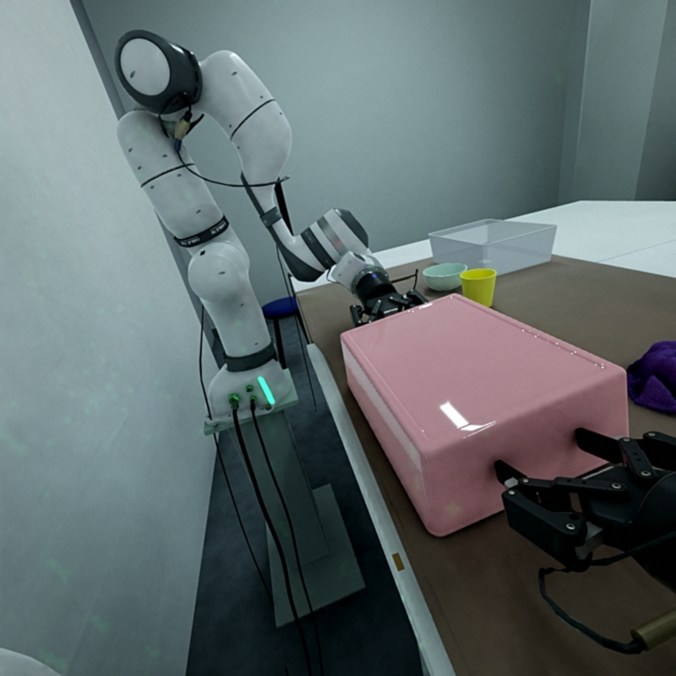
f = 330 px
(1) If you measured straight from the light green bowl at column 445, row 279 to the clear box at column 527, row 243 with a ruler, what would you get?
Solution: Best guess: 267 millimeters.
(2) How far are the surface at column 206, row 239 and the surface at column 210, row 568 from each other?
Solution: 1090 millimeters
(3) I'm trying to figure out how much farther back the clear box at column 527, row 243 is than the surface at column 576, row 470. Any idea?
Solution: by 586 millimeters
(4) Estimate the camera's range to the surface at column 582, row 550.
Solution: I'd say 208 millimeters.
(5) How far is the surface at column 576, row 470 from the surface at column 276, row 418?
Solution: 639 millimeters
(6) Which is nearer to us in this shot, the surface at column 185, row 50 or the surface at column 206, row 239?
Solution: Should be the surface at column 185, row 50.
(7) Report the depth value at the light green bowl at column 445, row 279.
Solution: Roughly 891 millimeters.
